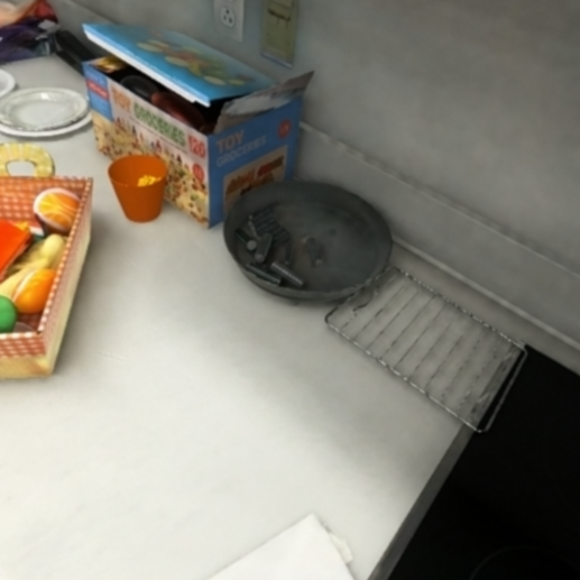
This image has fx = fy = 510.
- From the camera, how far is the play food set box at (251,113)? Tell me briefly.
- Maybe 27 inches.
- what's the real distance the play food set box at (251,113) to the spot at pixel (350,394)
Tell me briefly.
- 15 inches or so.
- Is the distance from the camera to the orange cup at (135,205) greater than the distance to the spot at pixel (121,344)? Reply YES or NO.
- YES.
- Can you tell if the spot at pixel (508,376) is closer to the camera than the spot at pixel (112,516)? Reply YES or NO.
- NO.
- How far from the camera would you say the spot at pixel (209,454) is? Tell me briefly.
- About 21 inches.
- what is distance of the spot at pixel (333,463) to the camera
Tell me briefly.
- Maybe 22 inches.
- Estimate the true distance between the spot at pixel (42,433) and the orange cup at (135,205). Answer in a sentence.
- It's about 13 inches.
